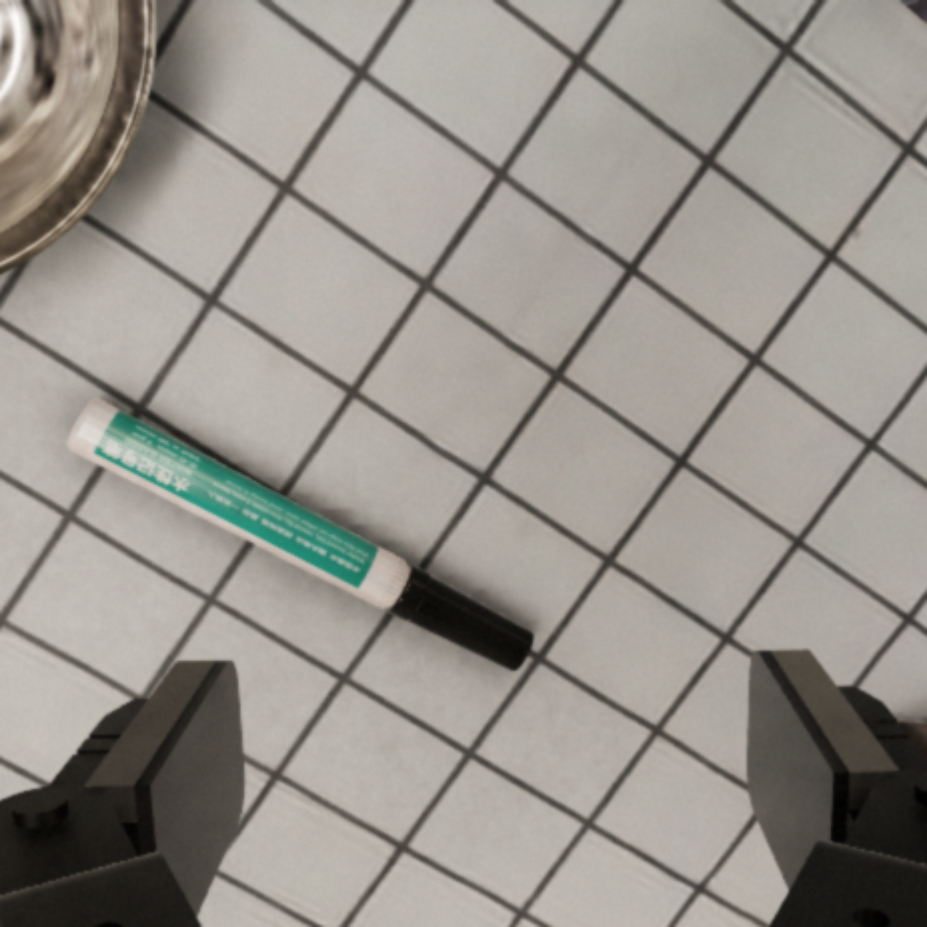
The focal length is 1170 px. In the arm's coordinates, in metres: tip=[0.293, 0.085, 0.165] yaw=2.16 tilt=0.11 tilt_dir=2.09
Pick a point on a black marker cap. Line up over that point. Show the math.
Black marker cap: at (423, 597)
Going straight down, the gripper lands at: (423, 436)
Gap right in the image ~ -0.002 m
Gap up in the image ~ -0.046 m
Image right, in the arm's axes = (cos(yaw), sin(yaw)) = (cos(2.16), sin(2.16)) = (-0.556, 0.831)
Image up, in the arm's axes = (-sin(yaw), cos(yaw)) = (-0.831, -0.556)
Move = gap right * image right + gap up * image up = -0.002 * (-0.556, 0.831) + (-0.046) * (-0.831, -0.556) = (0.039, 0.024) m
Target = tip + move = (0.293, 0.085) + (0.039, 0.024) = (0.332, 0.109) m
Distance to move = sqrt(0.039**2 + 0.024**2) = 0.046 m
Lined up already (within 0.02 m)? 0.046 >= 0.02, so no
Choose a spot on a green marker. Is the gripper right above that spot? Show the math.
Green marker: at (183, 471)
Going straight down, the gripper lands at: (423, 436)
Gap right in the image ~ -0.068 m
Gap up in the image ~ -0.004 m
Image right, in the arm's axes = (cos(yaw), sin(yaw)) = (cos(2.16), sin(2.16)) = (-0.556, 0.831)
Image up, in the arm's axes = (-sin(yaw), cos(yaw)) = (-0.831, -0.556)
Move = gap right * image right + gap up * image up = -0.068 * (-0.556, 0.831) + (-0.004) * (-0.831, -0.556) = (0.041, -0.054) m
Target = tip + move = (0.293, 0.085) + (0.041, -0.054) = (0.334, 0.031) m
Distance to move = sqrt(0.041**2 + (-0.054)**2) = 0.068 m
Lined up (within 0.02 m)? 0.068 >= 0.02, so no
